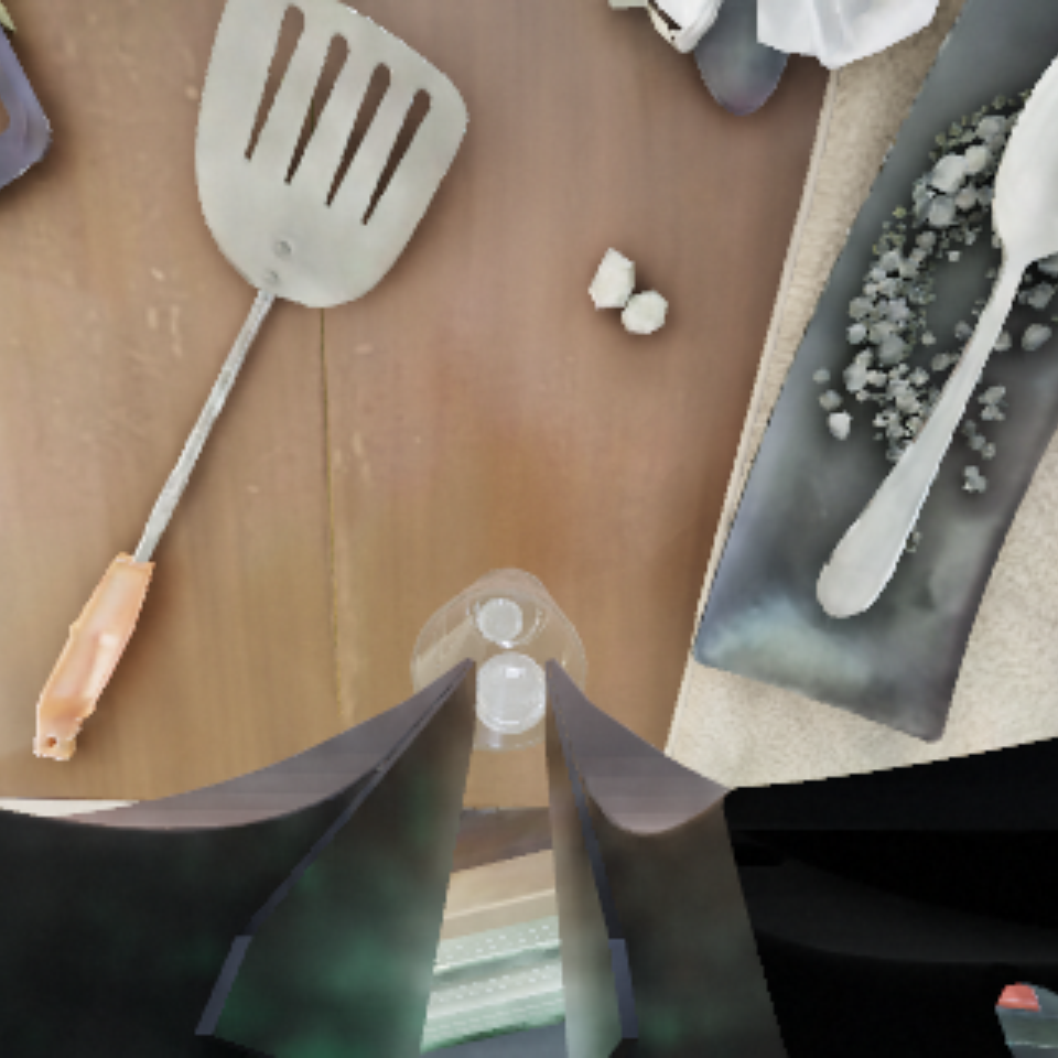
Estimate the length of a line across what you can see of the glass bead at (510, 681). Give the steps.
Real size ≈ 1.8 cm
Edge pixels: (510, 652), (510, 733)
Apparent size = 733 − 652 = 81 px
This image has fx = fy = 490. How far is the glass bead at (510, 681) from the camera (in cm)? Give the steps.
Distance = focal length × real size / apparent size = 490 × 1.8 / 81 = 10.9 cm
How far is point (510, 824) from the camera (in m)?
0.352
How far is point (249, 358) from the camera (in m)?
0.194
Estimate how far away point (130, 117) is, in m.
0.180
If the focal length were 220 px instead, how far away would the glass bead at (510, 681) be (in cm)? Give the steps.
Distance = focal length × real size / apparent size = 220 × 1.8 / 81 = 4.9 cm
